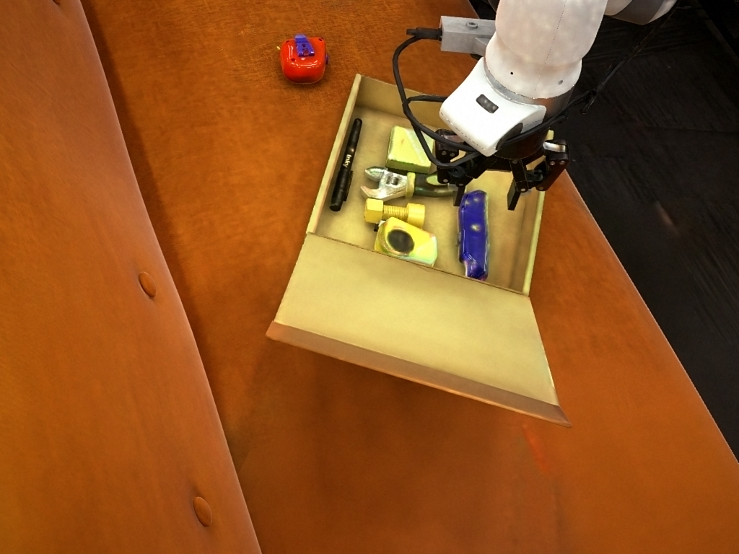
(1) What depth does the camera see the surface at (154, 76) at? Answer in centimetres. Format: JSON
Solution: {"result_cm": 119.4}
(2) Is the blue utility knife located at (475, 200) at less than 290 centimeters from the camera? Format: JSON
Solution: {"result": true}
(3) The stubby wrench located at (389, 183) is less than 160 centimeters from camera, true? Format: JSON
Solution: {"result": true}
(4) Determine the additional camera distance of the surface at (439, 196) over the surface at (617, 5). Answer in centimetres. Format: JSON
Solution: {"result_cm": 26.5}
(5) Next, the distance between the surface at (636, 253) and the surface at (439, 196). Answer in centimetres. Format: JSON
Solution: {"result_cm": 73.3}
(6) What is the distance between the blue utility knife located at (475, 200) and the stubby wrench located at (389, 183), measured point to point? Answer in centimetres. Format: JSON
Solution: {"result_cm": 10.1}
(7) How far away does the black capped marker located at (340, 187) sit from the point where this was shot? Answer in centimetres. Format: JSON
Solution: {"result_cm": 112.7}
